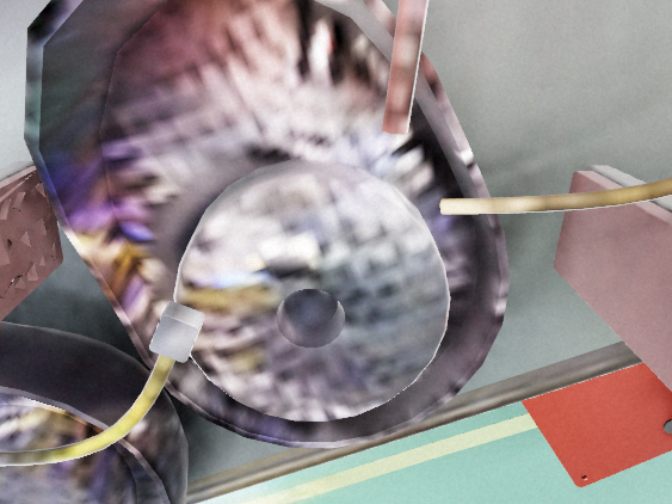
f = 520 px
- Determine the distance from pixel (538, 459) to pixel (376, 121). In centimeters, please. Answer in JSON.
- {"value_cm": 131.3}
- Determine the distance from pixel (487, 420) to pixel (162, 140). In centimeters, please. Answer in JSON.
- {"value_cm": 120.4}
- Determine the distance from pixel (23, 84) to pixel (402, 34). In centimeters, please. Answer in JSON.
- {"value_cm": 8.4}
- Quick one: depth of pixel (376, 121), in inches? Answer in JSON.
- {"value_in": 3.3}
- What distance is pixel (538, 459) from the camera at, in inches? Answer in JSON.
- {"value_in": 47.8}
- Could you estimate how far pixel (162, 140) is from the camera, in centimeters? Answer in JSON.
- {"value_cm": 8.3}
